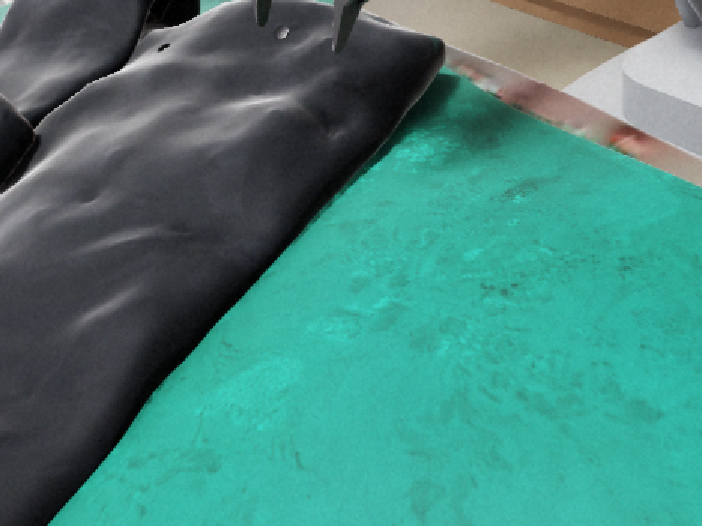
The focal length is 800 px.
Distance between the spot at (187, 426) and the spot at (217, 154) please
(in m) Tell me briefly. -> Just about 0.190 meters.
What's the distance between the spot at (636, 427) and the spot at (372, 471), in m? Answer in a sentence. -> I get 0.114 meters.
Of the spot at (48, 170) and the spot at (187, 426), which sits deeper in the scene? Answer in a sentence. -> It would be the spot at (48, 170).
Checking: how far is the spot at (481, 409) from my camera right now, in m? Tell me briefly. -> Approximately 0.354 meters.
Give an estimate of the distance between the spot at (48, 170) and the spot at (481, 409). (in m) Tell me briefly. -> Close to 0.361 meters.
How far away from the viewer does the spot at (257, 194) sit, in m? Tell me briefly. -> Roughly 0.505 meters.
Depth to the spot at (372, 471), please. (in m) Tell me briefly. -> About 0.345 meters from the camera.
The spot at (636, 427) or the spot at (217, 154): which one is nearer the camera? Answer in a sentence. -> The spot at (636, 427) is closer.
